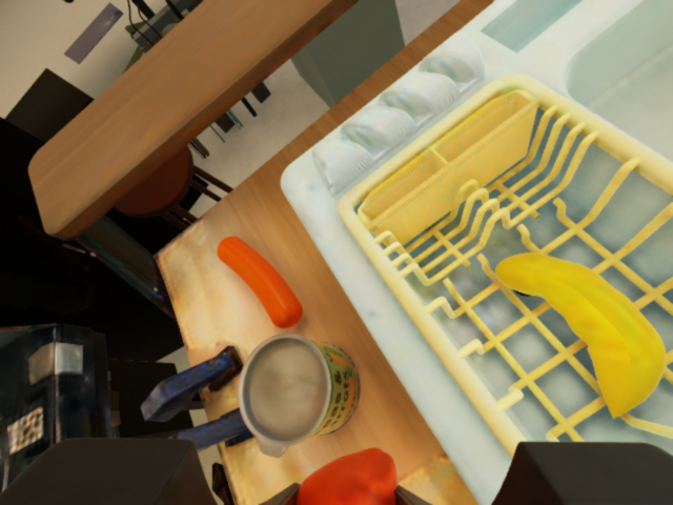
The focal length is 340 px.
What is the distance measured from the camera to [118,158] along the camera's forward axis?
29.5cm

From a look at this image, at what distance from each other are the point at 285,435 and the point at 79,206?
252 mm

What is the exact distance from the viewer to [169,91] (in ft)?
0.986

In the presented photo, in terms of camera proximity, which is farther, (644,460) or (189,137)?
(189,137)

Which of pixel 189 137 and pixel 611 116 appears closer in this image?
pixel 611 116

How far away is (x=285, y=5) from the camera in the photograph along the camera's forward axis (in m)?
0.281

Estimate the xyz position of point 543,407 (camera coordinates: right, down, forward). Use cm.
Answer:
(11.1, 8.3, 18.5)

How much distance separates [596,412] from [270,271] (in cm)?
22.8

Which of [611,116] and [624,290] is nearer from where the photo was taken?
[624,290]

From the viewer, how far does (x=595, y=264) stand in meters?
0.198

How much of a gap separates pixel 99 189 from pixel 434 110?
0.272m

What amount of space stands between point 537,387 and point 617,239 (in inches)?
3.83

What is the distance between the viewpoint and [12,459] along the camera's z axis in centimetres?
41.9

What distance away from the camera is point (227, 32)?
0.299m

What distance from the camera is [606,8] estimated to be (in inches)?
7.51

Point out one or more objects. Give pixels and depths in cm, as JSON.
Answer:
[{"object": "orange red toy sausage", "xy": [256, 276], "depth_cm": 28.4}, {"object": "yellow banana", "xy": [592, 318], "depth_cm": 16.2}, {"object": "yellow dish rack", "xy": [442, 152], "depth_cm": 19.8}]

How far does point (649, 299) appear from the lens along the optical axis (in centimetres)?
17.7

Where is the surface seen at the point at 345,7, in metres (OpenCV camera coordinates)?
(0.007, -0.192, 0.271)
